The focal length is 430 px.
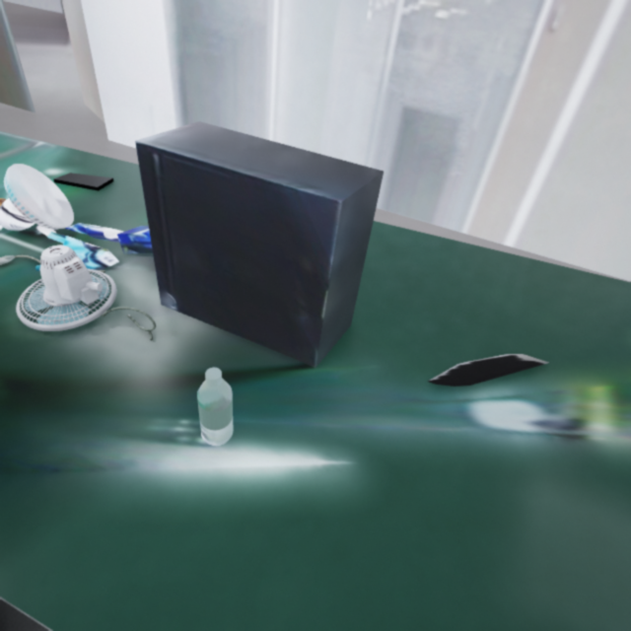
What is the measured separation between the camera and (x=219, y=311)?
1.045 m

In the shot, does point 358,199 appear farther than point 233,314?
No

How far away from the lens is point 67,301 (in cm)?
101.1

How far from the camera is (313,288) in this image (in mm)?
883

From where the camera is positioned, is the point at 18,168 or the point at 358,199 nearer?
the point at 358,199

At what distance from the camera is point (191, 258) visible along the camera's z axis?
3.220 feet

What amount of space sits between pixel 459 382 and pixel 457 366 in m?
0.052

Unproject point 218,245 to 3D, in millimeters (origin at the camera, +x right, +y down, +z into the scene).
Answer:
(-207, -150, 924)

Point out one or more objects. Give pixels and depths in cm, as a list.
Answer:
- dark phone [89, 181]: 157.8 cm
- white desk fan [59, 285]: 97.9 cm
- plastic water bottle [215, 401]: 74.8 cm
- black computer case [291, 284]: 90.1 cm

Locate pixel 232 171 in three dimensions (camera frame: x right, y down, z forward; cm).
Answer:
(-15.5, -26.8, 80.4)

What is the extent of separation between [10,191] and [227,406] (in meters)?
0.912

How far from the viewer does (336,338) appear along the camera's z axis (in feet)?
3.522

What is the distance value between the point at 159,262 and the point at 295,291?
36.3cm

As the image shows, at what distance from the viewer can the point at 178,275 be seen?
1033 mm

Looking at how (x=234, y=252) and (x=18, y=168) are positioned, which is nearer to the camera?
(x=234, y=252)

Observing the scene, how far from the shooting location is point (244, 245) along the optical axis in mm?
895

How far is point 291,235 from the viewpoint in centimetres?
83.0

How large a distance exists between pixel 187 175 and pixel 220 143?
0.106 meters
